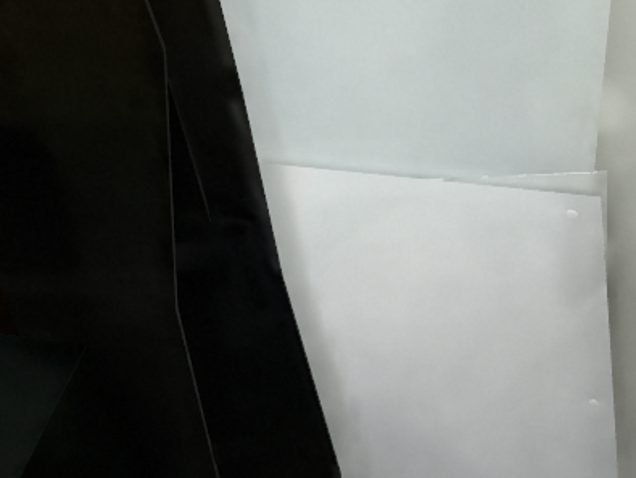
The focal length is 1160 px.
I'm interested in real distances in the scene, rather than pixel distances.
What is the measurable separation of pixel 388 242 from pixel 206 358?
0.311m

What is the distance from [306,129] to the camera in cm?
130.2

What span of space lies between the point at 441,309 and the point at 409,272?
0.232 ft

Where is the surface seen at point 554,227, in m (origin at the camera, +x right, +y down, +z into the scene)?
(0.264, -0.013, 1.287)

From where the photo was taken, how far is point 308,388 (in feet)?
4.958

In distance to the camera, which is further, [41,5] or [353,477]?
[353,477]

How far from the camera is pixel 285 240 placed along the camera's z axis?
1431 millimetres

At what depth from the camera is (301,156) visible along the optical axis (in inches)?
52.66

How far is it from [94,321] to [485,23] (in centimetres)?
63.3

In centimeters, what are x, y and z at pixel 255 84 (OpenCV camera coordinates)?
(-6.9, -17.0, 127.3)

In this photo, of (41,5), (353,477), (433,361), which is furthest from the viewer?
(353,477)

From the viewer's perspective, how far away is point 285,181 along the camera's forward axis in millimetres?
1355

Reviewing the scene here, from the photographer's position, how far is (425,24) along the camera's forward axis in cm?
114.5

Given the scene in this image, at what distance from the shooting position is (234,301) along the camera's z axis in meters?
1.426

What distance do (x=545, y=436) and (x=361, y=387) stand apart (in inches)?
10.09

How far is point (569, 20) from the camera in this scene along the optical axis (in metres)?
1.092

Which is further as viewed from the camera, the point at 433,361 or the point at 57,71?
the point at 433,361

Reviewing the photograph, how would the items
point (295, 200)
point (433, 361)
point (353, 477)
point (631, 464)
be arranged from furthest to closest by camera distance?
point (353, 477) → point (631, 464) → point (433, 361) → point (295, 200)

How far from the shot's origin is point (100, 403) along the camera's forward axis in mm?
1508

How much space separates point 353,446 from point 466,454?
0.558 feet

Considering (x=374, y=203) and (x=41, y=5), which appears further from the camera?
(x=374, y=203)

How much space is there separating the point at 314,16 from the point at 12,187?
1.292 ft

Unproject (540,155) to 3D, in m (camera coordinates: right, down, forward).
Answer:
(0.237, -0.089, 1.230)
